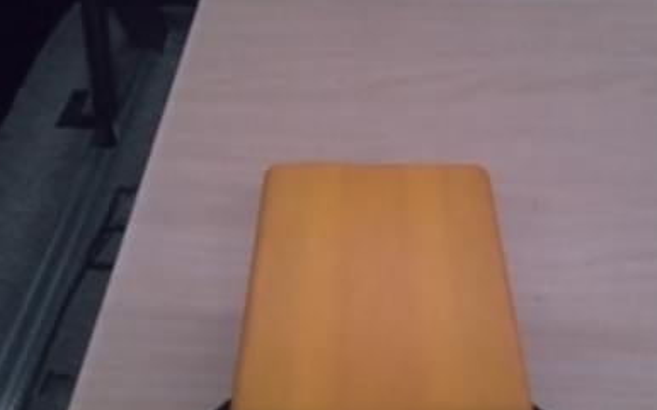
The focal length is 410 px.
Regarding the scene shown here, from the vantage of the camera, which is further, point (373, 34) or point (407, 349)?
point (373, 34)

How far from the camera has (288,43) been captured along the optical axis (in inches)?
11.59

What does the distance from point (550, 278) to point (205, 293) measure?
179 mm

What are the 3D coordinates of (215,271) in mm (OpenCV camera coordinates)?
(-58, 34, 218)

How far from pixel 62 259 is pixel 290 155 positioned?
2.738 feet

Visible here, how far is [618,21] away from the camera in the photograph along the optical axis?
0.957 ft

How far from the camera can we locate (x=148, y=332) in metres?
0.205

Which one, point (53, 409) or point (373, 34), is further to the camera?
point (53, 409)

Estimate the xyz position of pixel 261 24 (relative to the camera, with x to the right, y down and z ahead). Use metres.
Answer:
(-0.049, -0.135, 0.305)

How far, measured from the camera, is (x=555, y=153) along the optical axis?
0.240 meters

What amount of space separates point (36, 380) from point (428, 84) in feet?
2.942

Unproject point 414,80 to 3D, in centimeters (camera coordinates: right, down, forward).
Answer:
(6.0, -8.5, 27.3)

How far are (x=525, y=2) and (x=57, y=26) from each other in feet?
4.578

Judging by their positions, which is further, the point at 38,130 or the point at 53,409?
the point at 38,130

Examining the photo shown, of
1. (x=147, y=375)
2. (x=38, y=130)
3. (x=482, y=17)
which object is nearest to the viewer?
(x=147, y=375)

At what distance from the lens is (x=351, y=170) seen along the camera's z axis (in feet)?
0.404

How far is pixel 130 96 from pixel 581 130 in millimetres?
1098

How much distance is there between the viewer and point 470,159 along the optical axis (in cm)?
24.2

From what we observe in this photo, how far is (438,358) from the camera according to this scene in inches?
3.76

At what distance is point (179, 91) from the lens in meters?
0.277

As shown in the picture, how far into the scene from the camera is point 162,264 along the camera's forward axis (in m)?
0.221

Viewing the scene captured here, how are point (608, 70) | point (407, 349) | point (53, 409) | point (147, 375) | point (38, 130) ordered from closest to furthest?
1. point (407, 349)
2. point (147, 375)
3. point (608, 70)
4. point (53, 409)
5. point (38, 130)

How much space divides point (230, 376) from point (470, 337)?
0.439 feet
